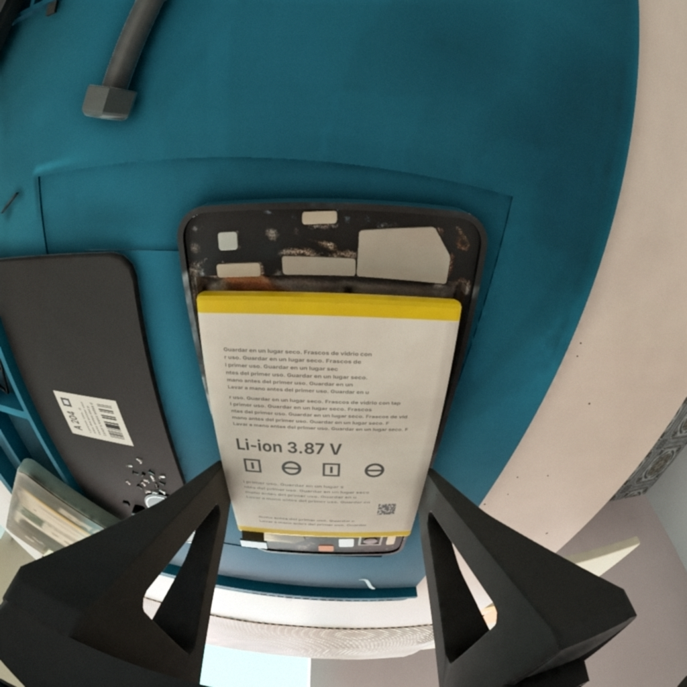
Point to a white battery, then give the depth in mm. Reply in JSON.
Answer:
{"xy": [327, 423], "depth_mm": 92}

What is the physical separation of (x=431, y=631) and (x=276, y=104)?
488 millimetres

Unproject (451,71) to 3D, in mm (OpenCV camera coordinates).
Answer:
(25, -64, 61)

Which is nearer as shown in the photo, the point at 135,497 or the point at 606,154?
the point at 606,154

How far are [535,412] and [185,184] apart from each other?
0.137 m

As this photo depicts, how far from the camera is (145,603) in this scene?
0.283 metres

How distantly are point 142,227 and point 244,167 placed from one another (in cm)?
3.4

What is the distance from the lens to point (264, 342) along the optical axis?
0.082 m

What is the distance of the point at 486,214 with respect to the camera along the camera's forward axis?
8.0 centimetres

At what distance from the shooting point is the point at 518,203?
0.077 metres

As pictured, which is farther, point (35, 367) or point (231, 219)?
point (35, 367)

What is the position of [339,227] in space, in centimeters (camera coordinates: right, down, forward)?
(-0.1, -2.7, 7.6)

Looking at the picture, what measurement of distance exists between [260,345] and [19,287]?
0.095m

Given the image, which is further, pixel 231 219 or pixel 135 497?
pixel 135 497

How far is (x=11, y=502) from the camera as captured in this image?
0.431ft

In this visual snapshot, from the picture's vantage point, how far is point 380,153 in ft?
0.237

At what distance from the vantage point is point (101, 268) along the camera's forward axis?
81mm

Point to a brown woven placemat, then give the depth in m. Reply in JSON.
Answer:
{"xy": [306, 637], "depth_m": 0.314}

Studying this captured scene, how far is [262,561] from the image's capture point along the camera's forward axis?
0.578 ft

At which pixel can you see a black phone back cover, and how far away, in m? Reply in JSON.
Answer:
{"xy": [94, 355], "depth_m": 0.096}
